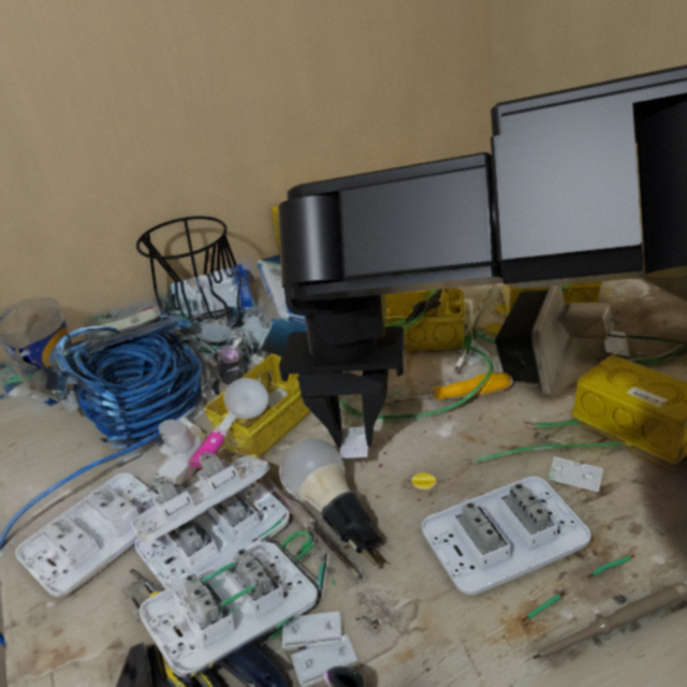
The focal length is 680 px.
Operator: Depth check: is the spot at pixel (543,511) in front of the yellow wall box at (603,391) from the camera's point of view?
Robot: Yes
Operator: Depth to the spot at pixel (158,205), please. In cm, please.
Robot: 83.9 cm
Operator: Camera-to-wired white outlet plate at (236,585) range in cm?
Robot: 51.8 cm
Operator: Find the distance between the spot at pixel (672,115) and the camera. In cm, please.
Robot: 36.0 cm
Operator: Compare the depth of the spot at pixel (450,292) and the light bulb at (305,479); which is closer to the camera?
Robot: The light bulb at (305,479)
